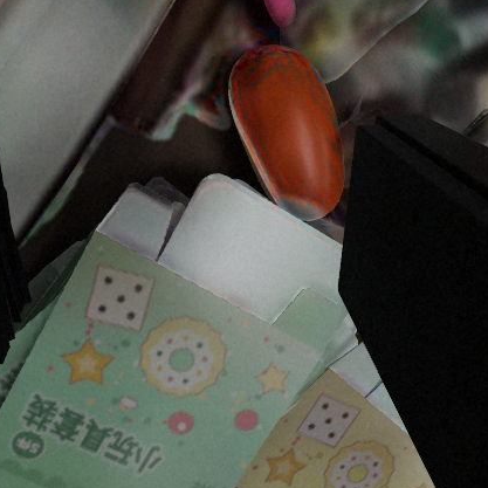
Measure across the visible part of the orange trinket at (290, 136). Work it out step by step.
True span ≈ 5.6 cm
Endpoints: (261, 45), (318, 218)
Span in pixels = sqrt((318 - 261)^2 + (218 - 45)^2) = 182 px
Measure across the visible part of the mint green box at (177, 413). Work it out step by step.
True span ≈ 8.5 cm
Endpoints: (41, 331), (252, 459)
Span in pixels = sqrt((252 - 41)^2 + (459 - 331)^2) = 247 px
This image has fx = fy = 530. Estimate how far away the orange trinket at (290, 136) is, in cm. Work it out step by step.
Depth = focal length * true span / span in pixels = 530 * 5.6 / 182 = 16.3 cm
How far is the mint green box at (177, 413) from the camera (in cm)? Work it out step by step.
Depth = focal length * true span / span in pixels = 530 * 8.5 / 247 = 18.2 cm
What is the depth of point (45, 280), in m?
0.191
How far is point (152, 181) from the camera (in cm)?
16.6
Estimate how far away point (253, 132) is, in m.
0.164
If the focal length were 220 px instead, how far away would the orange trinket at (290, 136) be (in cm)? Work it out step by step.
Depth = focal length * true span / span in pixels = 220 * 5.6 / 182 = 6.8 cm
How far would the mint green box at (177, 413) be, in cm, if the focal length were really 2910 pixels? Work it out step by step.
Depth = focal length * true span / span in pixels = 2910 * 8.5 / 247 = 100.1 cm
